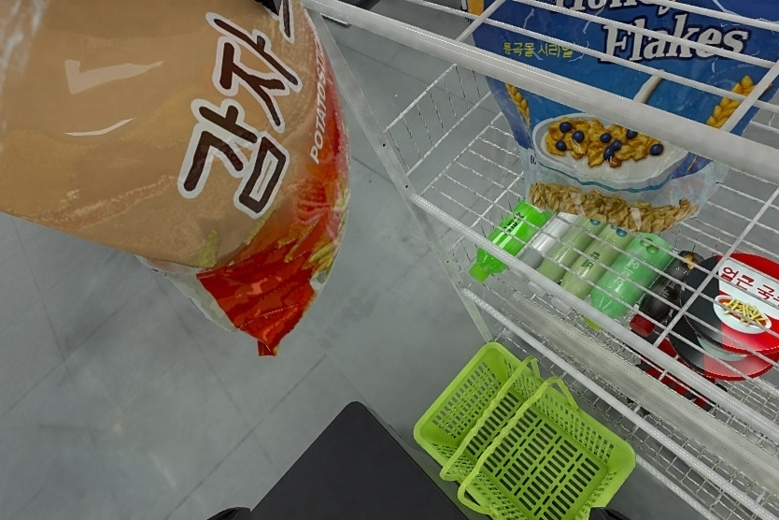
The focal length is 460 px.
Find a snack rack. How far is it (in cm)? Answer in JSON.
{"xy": [766, 166], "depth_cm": 18.3}
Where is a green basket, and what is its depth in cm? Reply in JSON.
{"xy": [588, 498], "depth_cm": 91.7}
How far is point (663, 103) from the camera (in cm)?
36.1
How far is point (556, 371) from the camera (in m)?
1.072
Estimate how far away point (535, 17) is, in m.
0.386
